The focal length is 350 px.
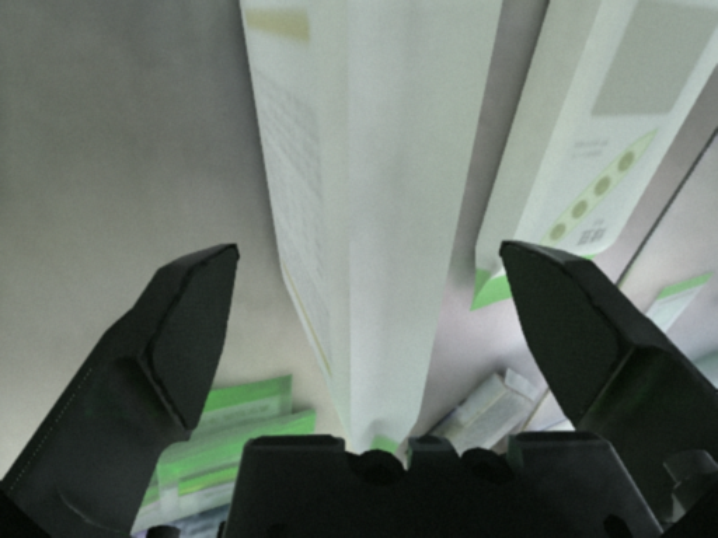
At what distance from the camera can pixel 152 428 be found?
0.070 m

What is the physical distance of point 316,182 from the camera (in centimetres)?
10.0

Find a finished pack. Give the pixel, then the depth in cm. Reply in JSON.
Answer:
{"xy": [355, 84], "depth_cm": 6.6}

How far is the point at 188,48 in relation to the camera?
0.149m

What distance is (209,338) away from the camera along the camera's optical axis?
0.085 m

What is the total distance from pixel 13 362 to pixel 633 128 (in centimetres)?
41.1

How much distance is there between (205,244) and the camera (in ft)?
0.660

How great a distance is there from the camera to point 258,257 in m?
0.220

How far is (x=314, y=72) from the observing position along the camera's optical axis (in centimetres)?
7.9

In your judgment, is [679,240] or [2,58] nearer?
[2,58]

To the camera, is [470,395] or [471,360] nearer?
[471,360]

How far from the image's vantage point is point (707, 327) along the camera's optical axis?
2.494ft

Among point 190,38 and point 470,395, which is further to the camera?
point 470,395

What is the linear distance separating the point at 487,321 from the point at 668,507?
0.327 metres

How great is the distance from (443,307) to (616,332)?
0.268 metres

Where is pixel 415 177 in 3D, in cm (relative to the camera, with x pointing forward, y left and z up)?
(8.9, -1.5, 2.4)

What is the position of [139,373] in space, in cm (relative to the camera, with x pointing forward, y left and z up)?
(6.1, 3.8, -1.8)

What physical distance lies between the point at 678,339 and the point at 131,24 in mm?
982
